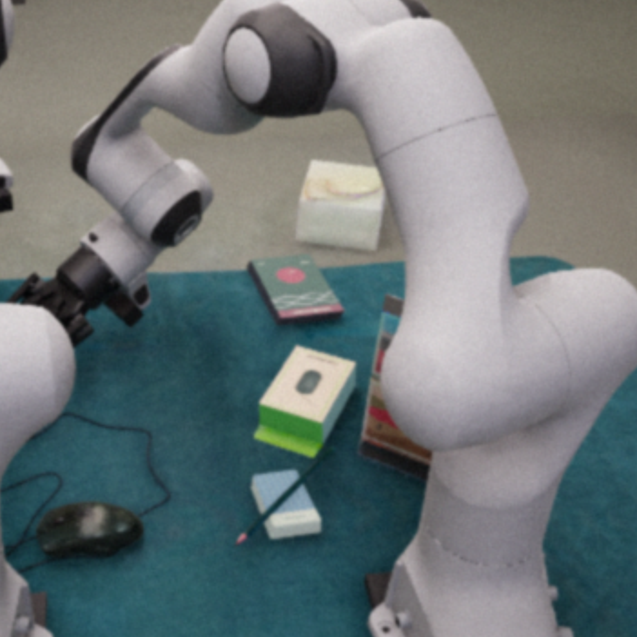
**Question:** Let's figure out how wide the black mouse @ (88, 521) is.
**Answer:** Probably around 0.06 m.

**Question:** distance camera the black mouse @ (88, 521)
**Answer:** Depth: 1.12 m.

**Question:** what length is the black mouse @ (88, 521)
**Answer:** It comes to about 0.11 m.

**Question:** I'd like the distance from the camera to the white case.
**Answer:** Approximately 3.02 m.

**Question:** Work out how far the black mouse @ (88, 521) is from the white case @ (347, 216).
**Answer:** ~2.01 m

